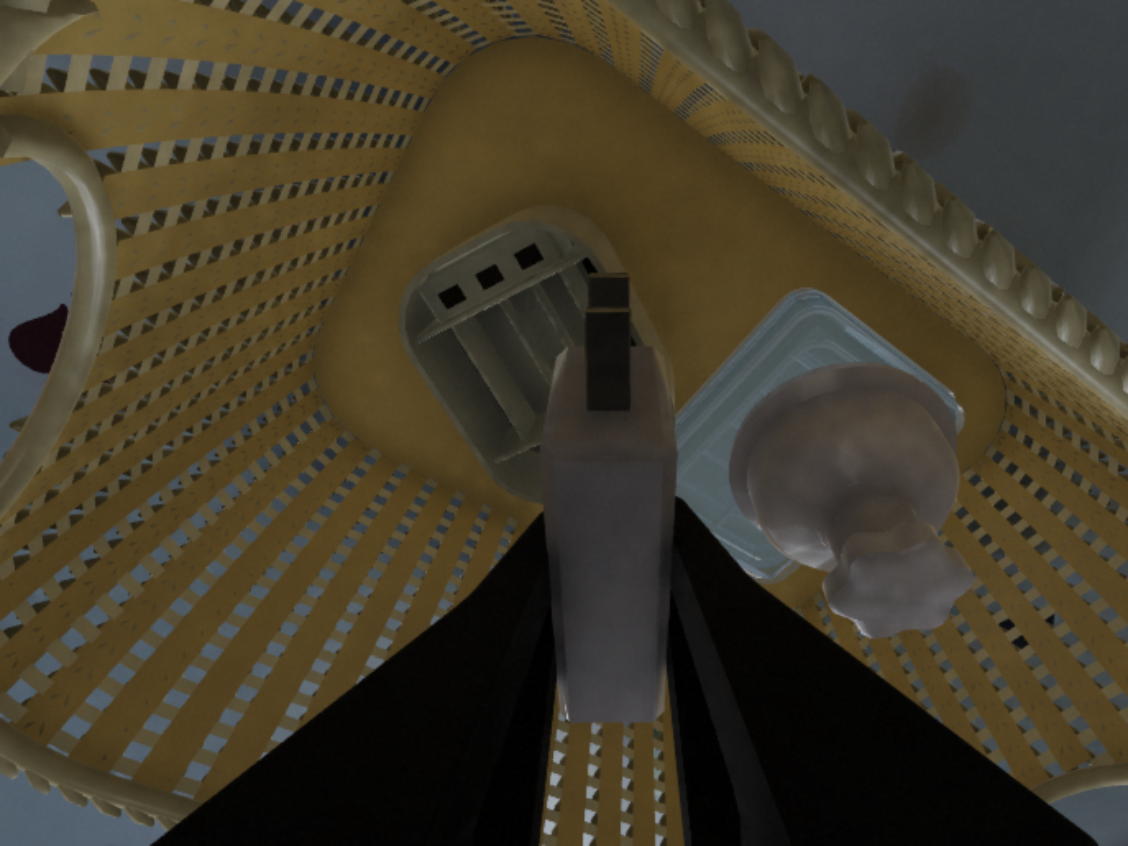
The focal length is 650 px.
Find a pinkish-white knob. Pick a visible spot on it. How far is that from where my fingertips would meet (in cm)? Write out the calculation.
Where the fingertips would meet: pixel (611, 531), depth ~ 11.5 cm
Pinkish-white knob: pixel (874, 473), depth ~ 13.1 cm
Forward = object depth - fingertip depth = 13.1 - 11.5 = 1.6 cm
Right of the fingertips ~ 5.3 cm
Down from the fingertips ~ -0.8 cm
Straight-line distance = sqrt(forward**2 + right**2 + down**2) = sqrt(1.6**2 + 5.3**2 + (-0.8)**2) = 5.6 cm
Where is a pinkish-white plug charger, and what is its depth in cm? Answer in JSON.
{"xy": [618, 585], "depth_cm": 9.4}
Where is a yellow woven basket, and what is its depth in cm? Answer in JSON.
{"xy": [480, 138], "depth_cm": 13.4}
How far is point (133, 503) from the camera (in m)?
0.119
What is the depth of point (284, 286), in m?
0.127
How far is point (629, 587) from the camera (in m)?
0.094
